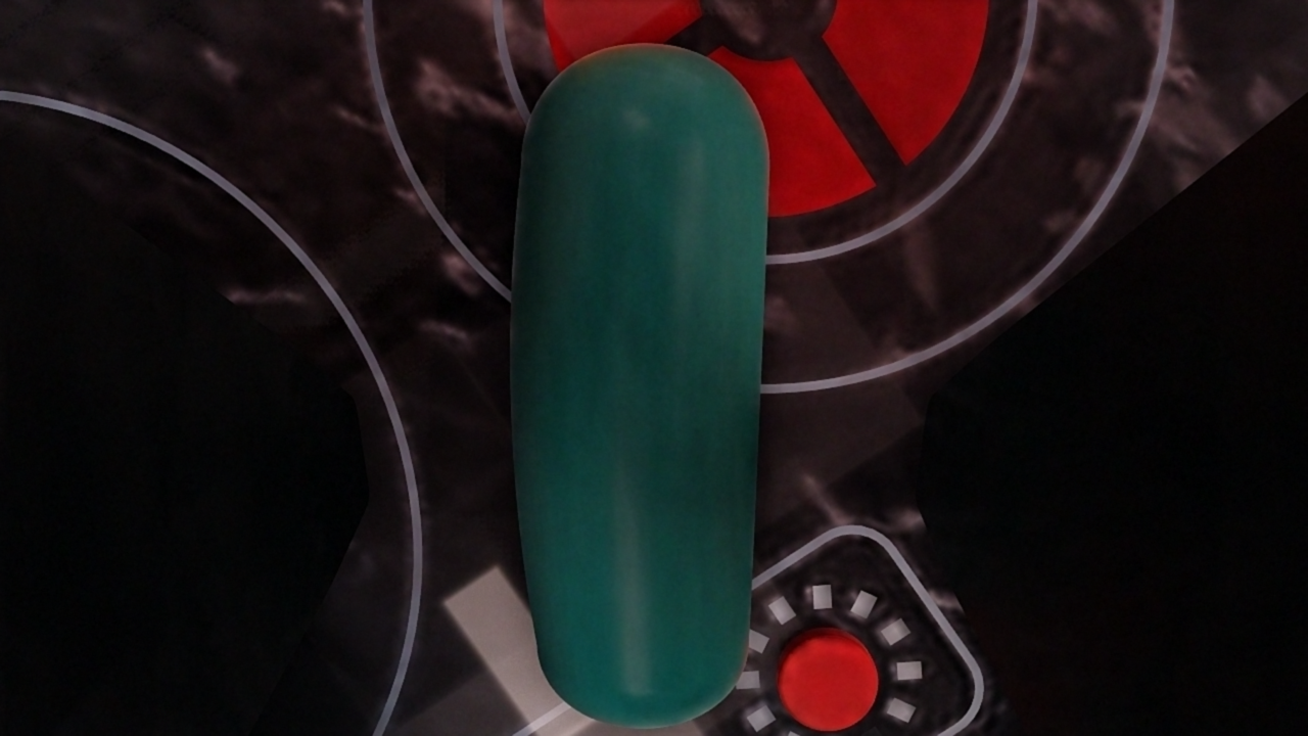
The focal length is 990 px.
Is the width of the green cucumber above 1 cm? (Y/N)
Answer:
Y
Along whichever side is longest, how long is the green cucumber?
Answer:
roughly 6.5 cm
